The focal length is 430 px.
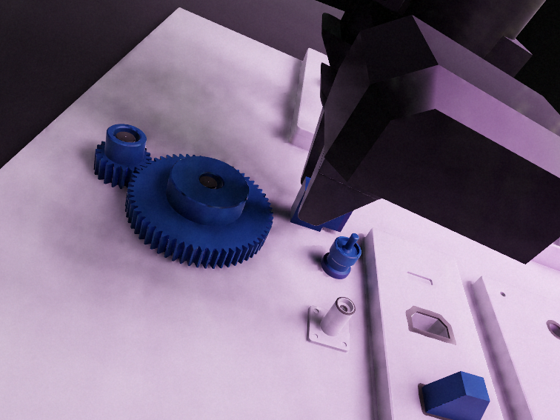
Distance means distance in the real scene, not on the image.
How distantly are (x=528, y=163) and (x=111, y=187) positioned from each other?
160 millimetres

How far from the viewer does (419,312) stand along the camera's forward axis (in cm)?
18.3

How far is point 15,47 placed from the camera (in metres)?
0.255

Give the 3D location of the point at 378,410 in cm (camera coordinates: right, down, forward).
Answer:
(3.6, 7.2, 14.9)

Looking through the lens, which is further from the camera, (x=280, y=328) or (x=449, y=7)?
(x=280, y=328)

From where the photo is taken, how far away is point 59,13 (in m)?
0.304

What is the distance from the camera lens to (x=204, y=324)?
15.3cm

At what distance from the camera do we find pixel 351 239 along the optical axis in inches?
7.29

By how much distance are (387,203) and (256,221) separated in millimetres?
104

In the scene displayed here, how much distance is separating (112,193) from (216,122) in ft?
0.299

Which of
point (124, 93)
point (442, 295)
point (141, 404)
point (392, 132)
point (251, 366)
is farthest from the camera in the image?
point (124, 93)

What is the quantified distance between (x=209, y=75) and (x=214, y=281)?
7.05 inches

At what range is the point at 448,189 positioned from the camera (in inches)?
3.48

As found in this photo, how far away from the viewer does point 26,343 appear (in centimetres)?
12.8

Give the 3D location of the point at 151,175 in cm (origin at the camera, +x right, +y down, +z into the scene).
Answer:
(-5.4, -1.4, 18.7)

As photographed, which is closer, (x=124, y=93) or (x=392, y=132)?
(x=392, y=132)

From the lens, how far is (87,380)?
0.413 feet
